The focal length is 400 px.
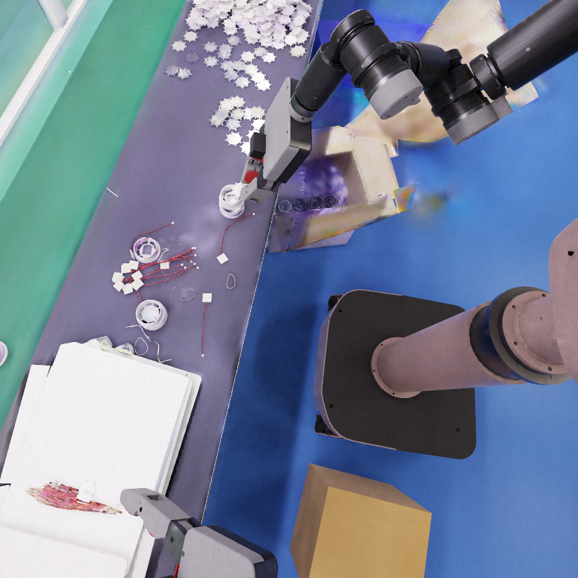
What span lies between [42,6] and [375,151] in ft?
3.673

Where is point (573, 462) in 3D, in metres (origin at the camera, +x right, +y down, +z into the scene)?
(1.030, 0.618, 1.579)

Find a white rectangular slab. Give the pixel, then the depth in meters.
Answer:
(77, 411), 0.729 meters

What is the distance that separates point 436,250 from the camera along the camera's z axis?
175.9 centimetres

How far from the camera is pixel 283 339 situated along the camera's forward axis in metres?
1.599

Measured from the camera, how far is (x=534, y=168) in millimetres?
1921

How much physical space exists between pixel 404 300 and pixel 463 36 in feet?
4.985

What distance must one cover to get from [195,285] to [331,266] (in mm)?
927

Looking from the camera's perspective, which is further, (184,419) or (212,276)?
(212,276)

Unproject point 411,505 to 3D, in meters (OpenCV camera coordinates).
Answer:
(0.344, 0.606, 1.226)

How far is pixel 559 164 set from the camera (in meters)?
1.939

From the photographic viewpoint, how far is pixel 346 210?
1323 mm

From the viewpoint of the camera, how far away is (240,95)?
1.002m

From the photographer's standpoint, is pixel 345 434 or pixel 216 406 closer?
pixel 216 406

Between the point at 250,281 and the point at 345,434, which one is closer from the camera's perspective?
the point at 250,281

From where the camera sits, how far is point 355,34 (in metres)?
0.448

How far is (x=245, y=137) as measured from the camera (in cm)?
96.8

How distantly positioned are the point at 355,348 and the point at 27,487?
0.953 m
